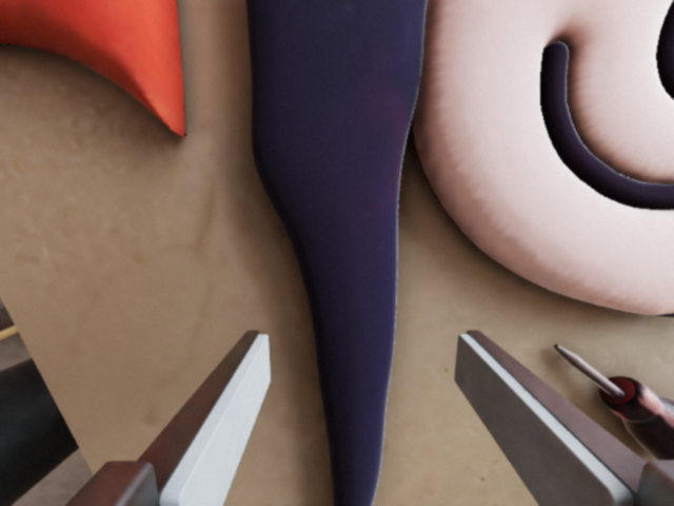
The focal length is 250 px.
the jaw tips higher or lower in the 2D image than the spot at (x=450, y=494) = higher
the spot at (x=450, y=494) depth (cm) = 15.9
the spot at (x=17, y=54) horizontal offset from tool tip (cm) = left: 17.9
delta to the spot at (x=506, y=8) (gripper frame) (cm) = right: 6.2, then up: 13.2, then forward: 4.4
